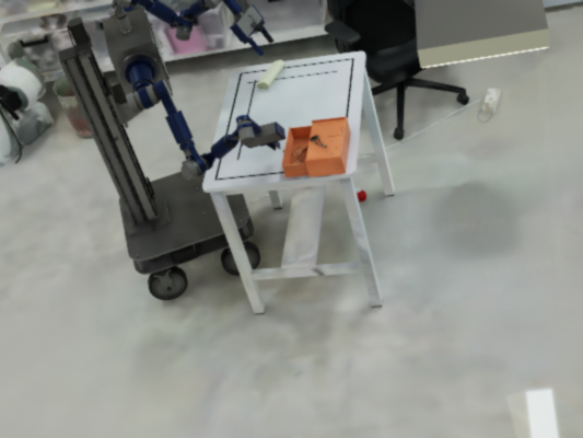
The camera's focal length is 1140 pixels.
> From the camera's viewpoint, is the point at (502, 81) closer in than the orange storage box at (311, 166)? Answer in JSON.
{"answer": false}
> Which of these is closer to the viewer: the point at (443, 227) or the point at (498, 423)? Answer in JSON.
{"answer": "point at (498, 423)"}
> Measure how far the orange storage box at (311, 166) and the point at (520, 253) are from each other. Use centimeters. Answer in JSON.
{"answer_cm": 113}
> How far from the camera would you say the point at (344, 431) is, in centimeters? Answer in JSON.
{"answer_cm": 444}
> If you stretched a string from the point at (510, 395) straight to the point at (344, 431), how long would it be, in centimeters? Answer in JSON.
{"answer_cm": 66}
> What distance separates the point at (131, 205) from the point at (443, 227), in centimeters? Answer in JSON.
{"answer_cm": 140}
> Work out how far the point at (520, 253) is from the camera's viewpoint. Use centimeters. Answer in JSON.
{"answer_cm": 492}
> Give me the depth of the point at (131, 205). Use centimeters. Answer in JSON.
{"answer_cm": 500}
